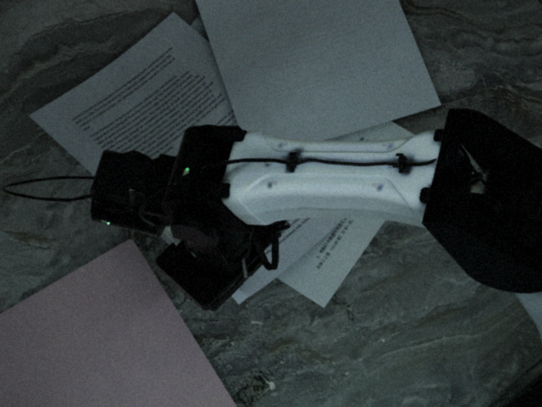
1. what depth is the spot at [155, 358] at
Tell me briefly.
145 centimetres or so.
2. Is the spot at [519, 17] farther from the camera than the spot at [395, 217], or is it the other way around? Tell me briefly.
Probably the spot at [519, 17].
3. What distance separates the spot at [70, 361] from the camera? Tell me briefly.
145 centimetres.
